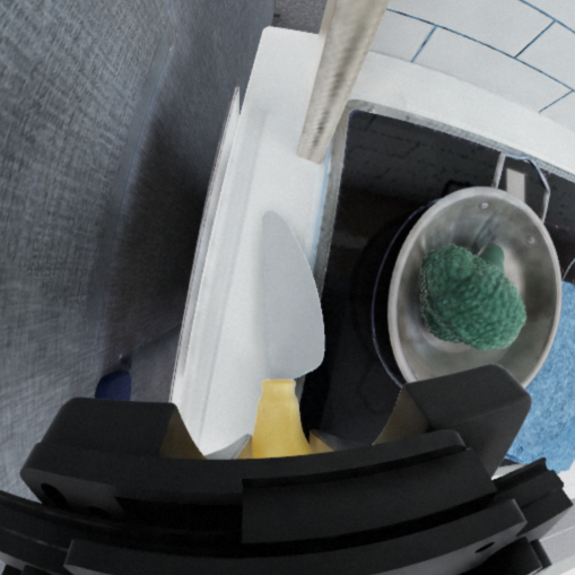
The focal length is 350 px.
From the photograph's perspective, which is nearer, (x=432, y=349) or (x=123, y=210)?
(x=432, y=349)

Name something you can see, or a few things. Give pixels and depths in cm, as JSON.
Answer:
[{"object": "knife", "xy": [296, 295], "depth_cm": 14.9}, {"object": "green toy vegetable", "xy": [489, 316], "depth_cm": 11.5}]

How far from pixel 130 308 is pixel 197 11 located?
0.28m

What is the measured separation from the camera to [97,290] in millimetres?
209

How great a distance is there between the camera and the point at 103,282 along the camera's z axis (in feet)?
0.71

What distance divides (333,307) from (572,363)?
159mm

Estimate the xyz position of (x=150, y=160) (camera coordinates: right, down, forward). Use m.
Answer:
(-0.111, -0.100, 0.250)

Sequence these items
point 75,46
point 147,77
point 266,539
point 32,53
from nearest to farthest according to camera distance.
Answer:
point 266,539
point 32,53
point 75,46
point 147,77

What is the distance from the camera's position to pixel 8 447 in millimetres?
122

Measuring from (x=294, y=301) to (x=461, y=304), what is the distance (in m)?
0.07

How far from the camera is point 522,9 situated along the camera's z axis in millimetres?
91

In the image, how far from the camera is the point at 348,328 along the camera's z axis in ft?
0.51

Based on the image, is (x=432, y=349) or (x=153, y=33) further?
(x=153, y=33)

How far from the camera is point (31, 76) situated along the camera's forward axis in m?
0.09

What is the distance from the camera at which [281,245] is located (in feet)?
0.49

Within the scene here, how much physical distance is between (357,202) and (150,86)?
177mm

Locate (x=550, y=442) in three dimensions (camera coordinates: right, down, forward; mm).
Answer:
(165, 105, 161)

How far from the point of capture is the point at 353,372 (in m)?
0.16
